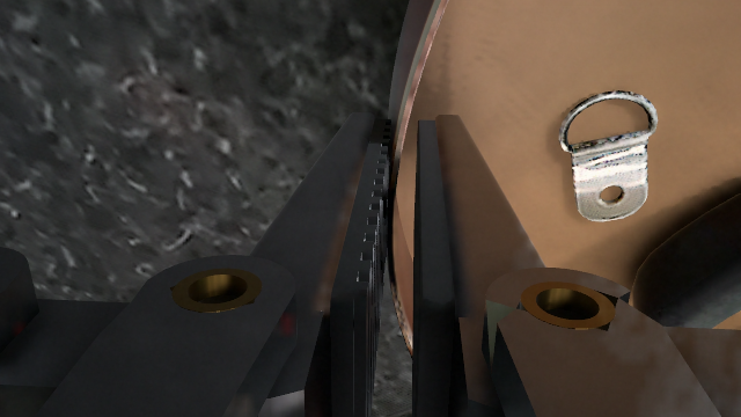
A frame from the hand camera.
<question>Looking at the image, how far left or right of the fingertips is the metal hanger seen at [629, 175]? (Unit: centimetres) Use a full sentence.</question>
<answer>To line the gripper up with the metal hanger seen at [629, 175], it needs to move 4.5 centimetres to the right.</answer>
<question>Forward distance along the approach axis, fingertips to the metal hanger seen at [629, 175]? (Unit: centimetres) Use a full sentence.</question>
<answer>Measured along the approach axis, the fingertips are short of the metal hanger seen at [629, 175] by 1.7 centimetres.</answer>
